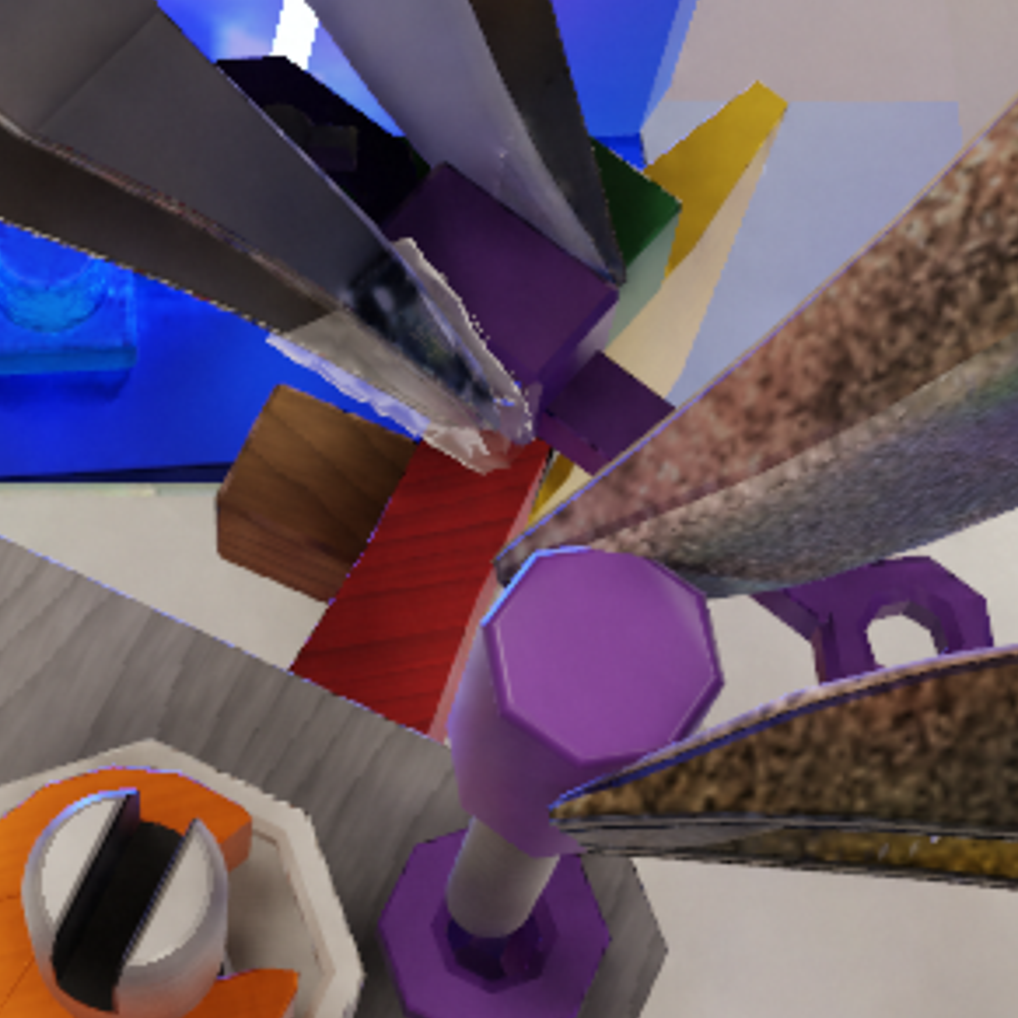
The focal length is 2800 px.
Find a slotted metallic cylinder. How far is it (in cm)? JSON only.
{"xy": [131, 928], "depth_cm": 19.8}
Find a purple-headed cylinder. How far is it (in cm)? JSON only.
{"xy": [540, 697], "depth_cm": 16.5}
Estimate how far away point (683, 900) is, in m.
0.434
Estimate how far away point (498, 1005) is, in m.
0.229
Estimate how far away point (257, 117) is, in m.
0.247
